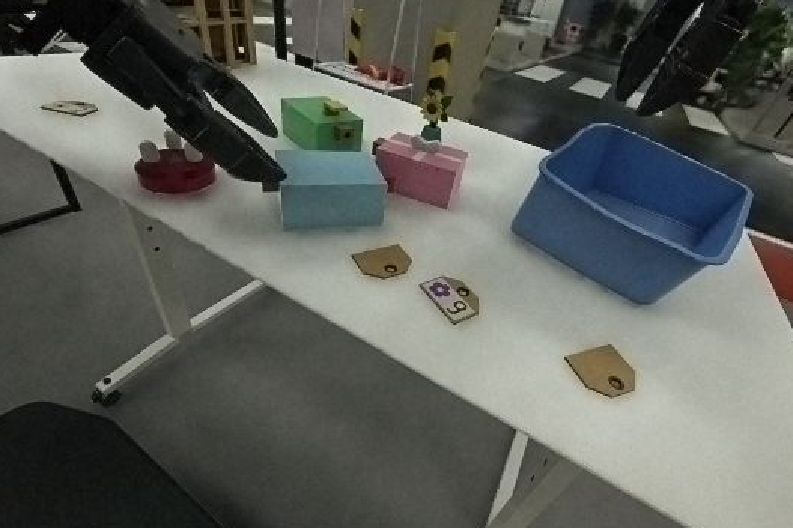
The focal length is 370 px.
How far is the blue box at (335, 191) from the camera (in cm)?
39.8
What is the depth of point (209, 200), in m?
0.40
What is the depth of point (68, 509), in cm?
52.8
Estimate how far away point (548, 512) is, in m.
0.93
